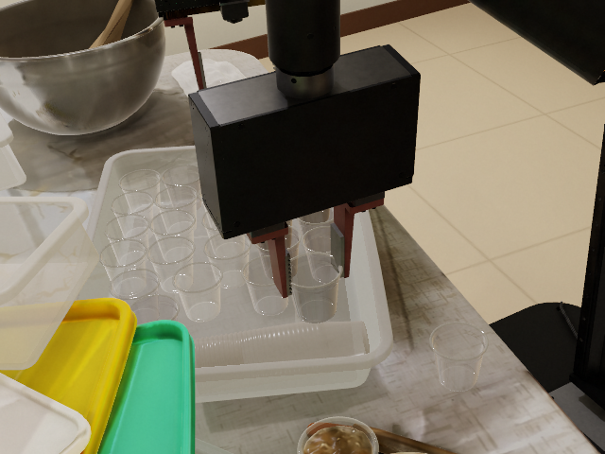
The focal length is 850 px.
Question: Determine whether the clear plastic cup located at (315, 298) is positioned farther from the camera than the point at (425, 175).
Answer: No.

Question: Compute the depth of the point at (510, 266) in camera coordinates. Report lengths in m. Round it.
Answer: 2.1 m.

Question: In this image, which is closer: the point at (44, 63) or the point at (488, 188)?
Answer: The point at (44, 63).

